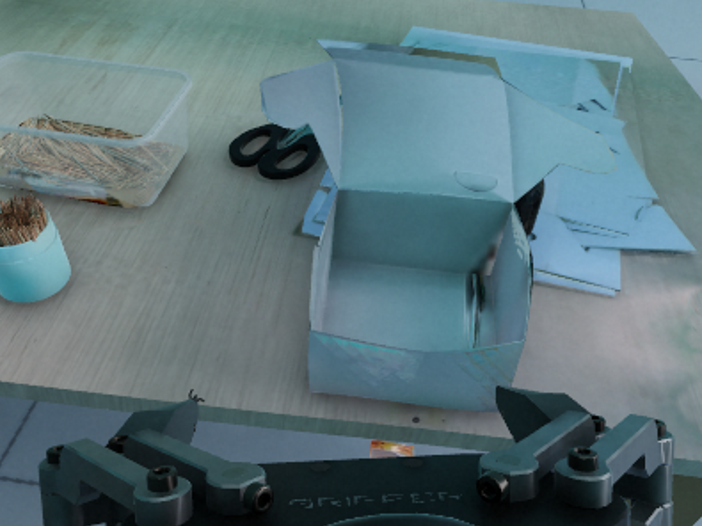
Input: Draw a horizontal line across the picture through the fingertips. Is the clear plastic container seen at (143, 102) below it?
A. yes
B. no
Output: B. no
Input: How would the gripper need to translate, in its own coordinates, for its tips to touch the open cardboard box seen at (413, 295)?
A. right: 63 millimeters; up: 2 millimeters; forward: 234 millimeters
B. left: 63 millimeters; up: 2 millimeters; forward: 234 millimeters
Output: A. right: 63 millimeters; up: 2 millimeters; forward: 234 millimeters
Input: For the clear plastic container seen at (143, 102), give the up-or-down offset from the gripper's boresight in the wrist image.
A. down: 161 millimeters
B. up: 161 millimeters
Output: B. up: 161 millimeters
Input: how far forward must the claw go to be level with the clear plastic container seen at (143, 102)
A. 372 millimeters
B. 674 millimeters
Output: A. 372 millimeters
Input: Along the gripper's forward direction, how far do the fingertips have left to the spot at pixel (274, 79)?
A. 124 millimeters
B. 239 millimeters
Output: B. 239 millimeters
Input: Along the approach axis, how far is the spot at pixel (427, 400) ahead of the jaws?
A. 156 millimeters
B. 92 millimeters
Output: A. 156 millimeters
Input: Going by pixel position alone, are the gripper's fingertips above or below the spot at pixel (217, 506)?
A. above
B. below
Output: A. above
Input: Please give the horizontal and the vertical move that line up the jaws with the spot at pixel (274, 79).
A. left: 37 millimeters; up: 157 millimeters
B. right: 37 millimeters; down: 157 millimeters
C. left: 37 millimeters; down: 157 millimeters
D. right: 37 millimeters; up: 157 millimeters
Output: A. left: 37 millimeters; up: 157 millimeters
